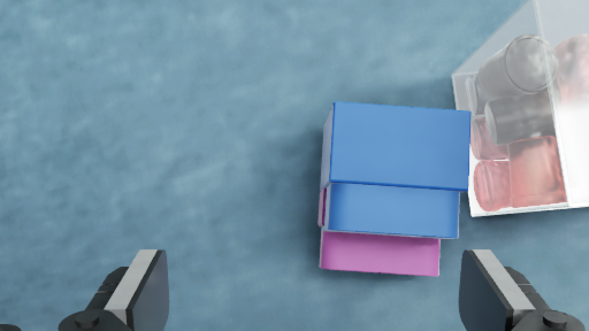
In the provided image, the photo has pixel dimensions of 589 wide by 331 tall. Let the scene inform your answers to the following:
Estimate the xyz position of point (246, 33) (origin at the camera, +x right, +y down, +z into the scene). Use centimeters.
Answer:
(-2.7, -7.4, 34.2)

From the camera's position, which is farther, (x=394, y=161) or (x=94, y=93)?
(x=94, y=93)

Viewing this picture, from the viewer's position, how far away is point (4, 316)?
31.8 cm

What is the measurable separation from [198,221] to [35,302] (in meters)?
0.095

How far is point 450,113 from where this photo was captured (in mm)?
274

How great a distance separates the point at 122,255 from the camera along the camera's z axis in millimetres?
324

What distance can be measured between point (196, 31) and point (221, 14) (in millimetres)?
17

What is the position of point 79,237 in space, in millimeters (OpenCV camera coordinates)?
(-115, 39, 325)

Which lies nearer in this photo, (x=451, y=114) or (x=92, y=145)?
(x=451, y=114)

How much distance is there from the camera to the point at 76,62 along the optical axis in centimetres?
33.7

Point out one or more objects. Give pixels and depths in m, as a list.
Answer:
- toy block (371, 191): 0.270 m

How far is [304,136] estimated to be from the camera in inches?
13.19

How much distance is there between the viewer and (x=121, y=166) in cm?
33.0

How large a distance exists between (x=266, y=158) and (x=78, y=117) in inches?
4.16

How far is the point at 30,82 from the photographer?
1.099 ft

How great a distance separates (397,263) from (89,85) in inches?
7.58

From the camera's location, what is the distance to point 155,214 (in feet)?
1.074
